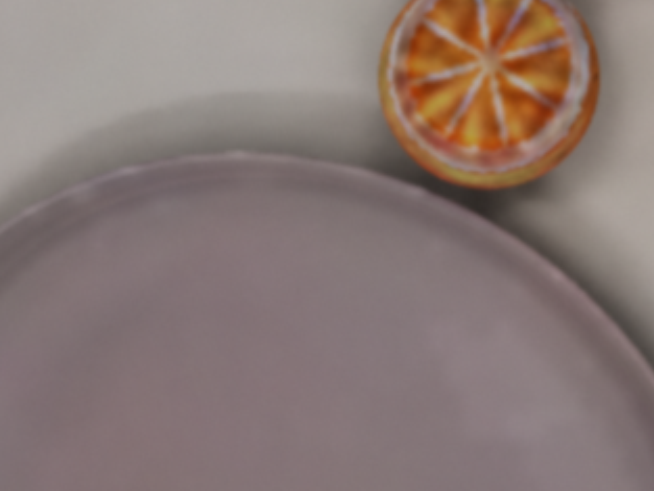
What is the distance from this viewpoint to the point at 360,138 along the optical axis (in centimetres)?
25.8

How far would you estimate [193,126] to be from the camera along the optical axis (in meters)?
0.27

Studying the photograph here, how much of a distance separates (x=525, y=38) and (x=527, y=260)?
6.1 cm

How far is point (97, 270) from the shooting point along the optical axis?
0.28m

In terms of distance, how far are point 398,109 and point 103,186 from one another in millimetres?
93

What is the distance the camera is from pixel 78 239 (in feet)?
0.93

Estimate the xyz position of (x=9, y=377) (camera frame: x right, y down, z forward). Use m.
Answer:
(-0.097, 0.039, 0.299)

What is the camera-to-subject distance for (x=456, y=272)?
254 millimetres

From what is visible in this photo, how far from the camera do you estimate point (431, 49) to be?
20.9 cm

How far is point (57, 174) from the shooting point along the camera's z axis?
0.29 m

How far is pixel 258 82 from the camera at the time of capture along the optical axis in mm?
263

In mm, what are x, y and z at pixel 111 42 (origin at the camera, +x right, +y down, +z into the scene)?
(-64, -62, 274)

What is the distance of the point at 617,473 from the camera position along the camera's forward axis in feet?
0.82

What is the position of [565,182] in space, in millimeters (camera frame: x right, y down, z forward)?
(68, -18, 244)
